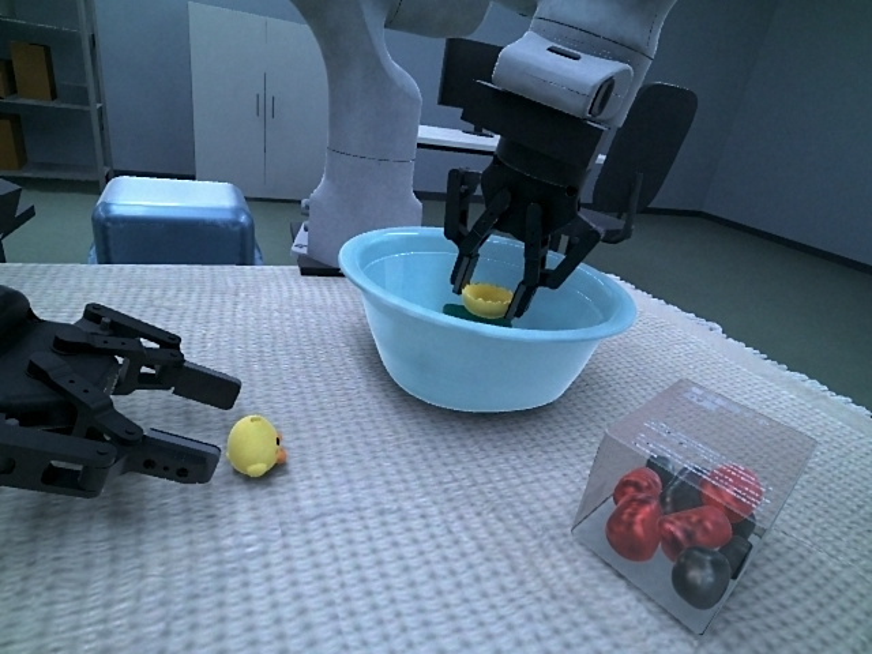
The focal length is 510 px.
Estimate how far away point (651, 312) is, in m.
0.702
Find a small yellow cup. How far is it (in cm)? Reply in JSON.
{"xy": [481, 294], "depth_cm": 48.1}
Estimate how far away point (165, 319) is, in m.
0.479
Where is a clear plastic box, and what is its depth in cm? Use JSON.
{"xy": [677, 523], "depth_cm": 25.5}
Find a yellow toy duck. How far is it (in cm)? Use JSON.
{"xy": [252, 457], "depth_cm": 30.3}
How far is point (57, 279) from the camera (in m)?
0.520
